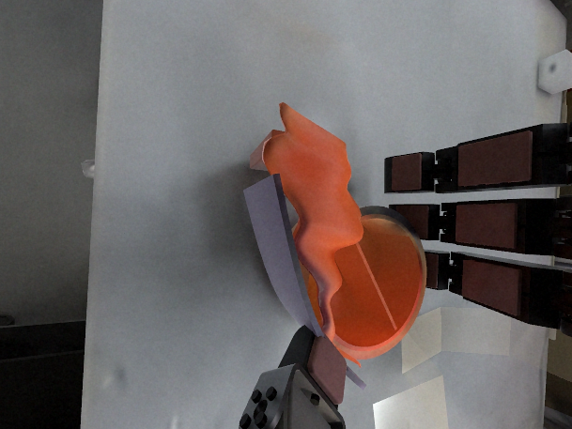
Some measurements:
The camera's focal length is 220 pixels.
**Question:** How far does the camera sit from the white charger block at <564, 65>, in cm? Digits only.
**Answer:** 30

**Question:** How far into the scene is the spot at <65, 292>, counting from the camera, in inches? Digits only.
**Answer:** 29

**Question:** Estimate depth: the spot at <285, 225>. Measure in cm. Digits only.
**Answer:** 9

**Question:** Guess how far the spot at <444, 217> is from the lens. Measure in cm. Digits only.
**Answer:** 15

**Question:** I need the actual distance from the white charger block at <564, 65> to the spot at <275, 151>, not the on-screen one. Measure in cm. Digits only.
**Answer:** 49

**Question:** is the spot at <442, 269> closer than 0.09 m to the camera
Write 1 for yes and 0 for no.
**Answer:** 0

